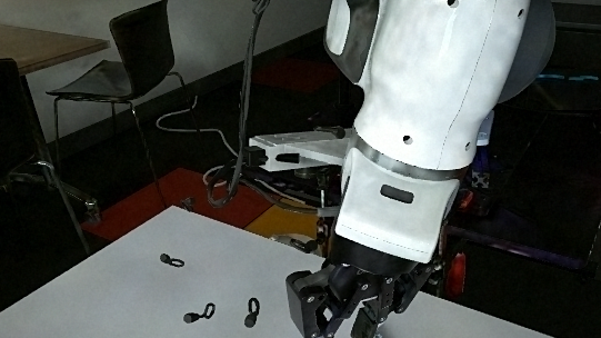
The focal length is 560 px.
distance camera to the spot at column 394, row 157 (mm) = 366
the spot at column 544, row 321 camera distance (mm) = 1735
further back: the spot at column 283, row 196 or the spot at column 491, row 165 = spot at column 283, row 196
